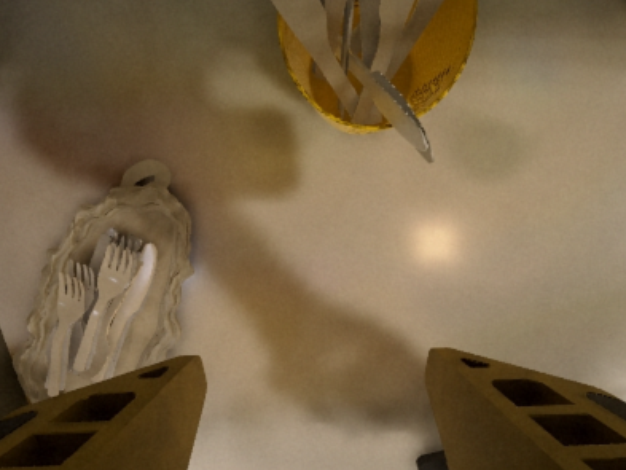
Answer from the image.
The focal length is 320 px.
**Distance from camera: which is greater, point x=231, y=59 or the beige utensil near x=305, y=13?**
Point x=231, y=59.

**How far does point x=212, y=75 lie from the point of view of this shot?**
Its depth is about 26.5 cm.

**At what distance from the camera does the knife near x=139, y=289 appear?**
Maybe 29.7 cm.

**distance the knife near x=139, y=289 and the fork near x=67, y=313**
I get 5.8 cm.

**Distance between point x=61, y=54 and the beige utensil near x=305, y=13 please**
About 22.7 cm.

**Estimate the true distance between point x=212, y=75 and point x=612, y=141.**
Close to 32.4 cm.

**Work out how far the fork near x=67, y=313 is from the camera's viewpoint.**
Its depth is about 28.0 cm.

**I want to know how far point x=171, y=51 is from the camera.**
About 26.3 cm from the camera.

